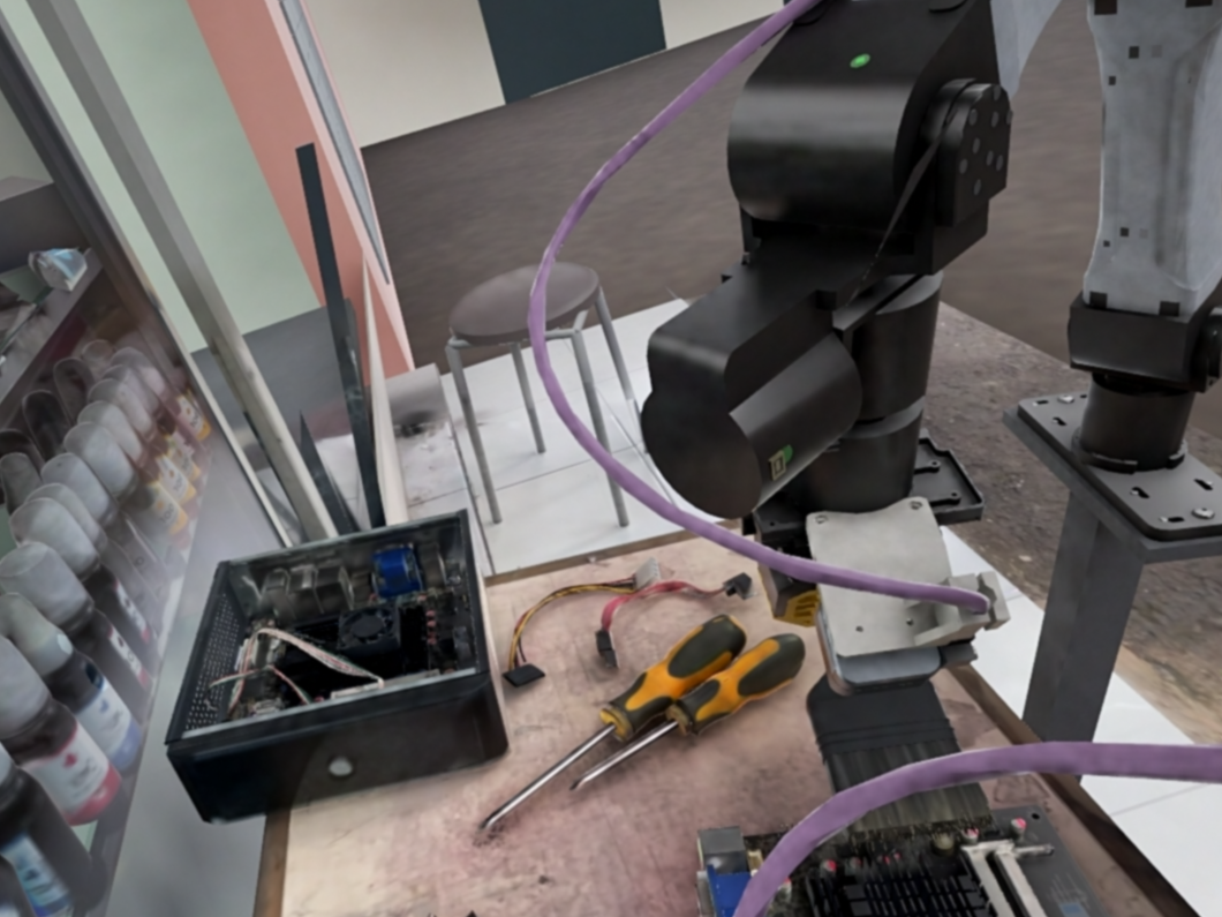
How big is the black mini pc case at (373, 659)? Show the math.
True span ≈ 19.6 cm
Endpoints: (175, 703), (493, 634)
Apparent span = √((493 - 175)² + (703 - 634)²) = 325 px
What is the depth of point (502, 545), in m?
1.864
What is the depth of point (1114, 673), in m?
1.237
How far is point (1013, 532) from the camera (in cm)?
162.9
